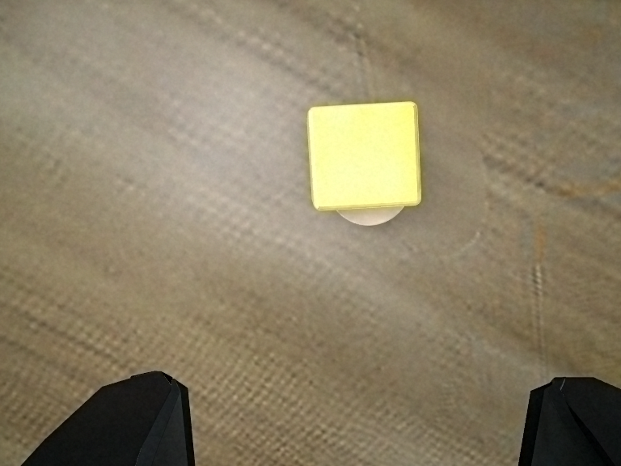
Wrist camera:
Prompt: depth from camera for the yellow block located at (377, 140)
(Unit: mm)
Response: 157 millimetres.

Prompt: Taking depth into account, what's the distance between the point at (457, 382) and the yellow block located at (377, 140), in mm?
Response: 117 millimetres.

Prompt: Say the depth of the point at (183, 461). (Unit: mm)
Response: 80 millimetres.

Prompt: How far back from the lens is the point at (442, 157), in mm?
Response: 216 millimetres.

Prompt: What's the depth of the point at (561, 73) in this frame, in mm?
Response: 214 millimetres.

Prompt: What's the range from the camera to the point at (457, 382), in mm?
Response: 226 millimetres.

